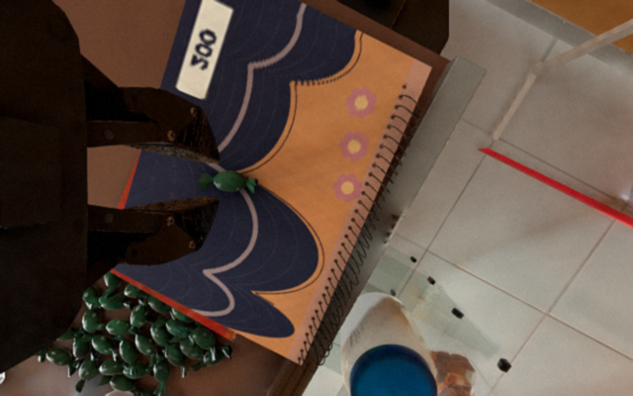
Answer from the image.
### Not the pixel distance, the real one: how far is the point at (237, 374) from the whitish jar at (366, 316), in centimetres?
My estimate is 22.2 centimetres.

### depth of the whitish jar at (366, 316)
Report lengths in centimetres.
I'd estimate 43.0 centimetres.

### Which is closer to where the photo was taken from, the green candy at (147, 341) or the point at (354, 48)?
It looks like the point at (354, 48) is nearer.

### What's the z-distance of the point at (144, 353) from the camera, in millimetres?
Estimated at 283 millimetres.

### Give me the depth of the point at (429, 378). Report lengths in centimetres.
The depth is 34.9 centimetres.

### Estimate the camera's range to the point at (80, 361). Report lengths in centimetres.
Close to 29.1 centimetres.

